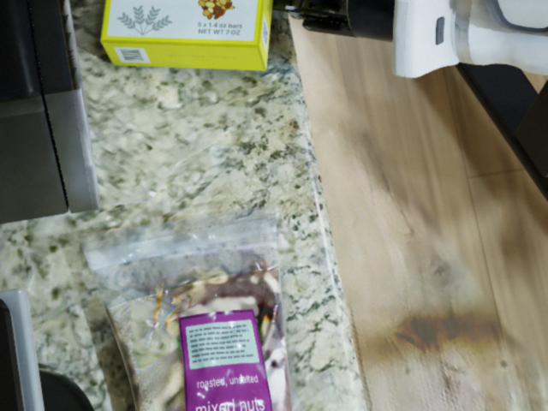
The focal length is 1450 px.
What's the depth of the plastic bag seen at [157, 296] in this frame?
114 centimetres.

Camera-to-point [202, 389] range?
111 centimetres.

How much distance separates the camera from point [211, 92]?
124 centimetres.

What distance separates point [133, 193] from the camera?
121 centimetres.

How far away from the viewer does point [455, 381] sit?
206 centimetres.

